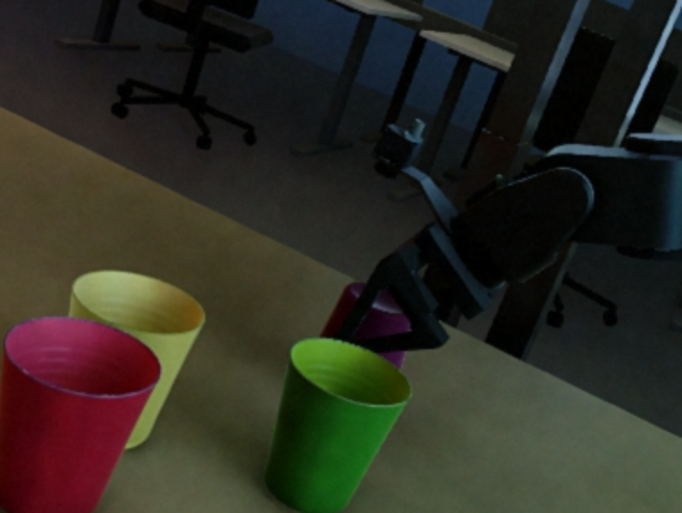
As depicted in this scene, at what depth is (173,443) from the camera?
59.9 centimetres

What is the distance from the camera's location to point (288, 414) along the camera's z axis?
1.837 feet

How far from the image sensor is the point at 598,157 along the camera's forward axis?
599 millimetres

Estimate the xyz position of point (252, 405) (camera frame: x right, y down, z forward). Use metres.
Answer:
(-0.060, 0.104, 0.673)

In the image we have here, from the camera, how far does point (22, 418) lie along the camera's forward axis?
46.8 centimetres

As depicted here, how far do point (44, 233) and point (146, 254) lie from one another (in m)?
0.086

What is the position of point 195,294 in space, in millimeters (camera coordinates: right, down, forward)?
(-120, 32, 813)

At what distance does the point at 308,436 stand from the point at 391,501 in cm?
10.0

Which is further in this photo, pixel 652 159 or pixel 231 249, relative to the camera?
pixel 231 249

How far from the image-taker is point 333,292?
92.2 centimetres

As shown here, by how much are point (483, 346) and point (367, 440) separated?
0.388 m

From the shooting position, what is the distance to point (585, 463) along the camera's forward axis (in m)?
0.761

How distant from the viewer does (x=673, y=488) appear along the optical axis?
77.2 centimetres

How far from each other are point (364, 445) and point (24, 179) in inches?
20.22

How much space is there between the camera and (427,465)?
676 mm
